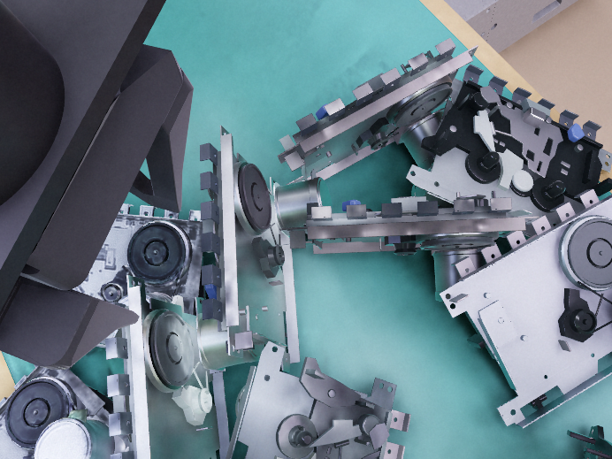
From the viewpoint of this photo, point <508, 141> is 0.339 m away.
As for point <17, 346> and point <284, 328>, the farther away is point <284, 328>.
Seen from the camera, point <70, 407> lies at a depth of 0.334 m.
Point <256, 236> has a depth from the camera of 0.328 m.
